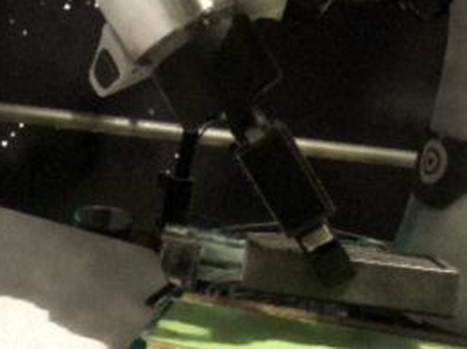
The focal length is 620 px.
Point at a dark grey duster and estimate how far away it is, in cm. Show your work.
Position in the image: (394, 289)
Edge pixels: (243, 261), (459, 289)
Size in pixels = √((459 - 243)² + (289 - 261)²) = 218 px
Real size ≈ 12.6 cm
Depth = focal length × real size / size in pixels = 620 × 12.6 / 218 = 35.8 cm
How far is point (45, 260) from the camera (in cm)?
49.9
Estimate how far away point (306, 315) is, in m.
0.449
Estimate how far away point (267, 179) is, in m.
0.339
